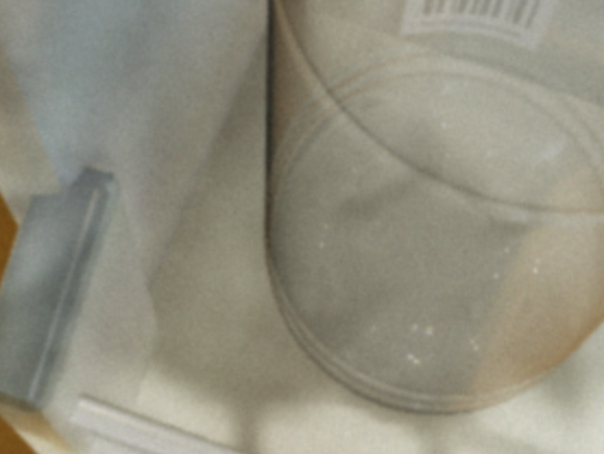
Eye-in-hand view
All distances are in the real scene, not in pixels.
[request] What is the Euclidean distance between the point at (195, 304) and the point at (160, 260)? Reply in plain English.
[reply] Taking depth into account, the point at (195, 304) and the point at (160, 260) are 1.0 cm apart.
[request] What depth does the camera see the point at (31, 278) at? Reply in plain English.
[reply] The depth of the point at (31, 278) is 19.9 cm.
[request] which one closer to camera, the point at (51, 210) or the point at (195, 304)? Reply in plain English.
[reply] Of the point at (51, 210) and the point at (195, 304), the lower depth value goes to the point at (51, 210).
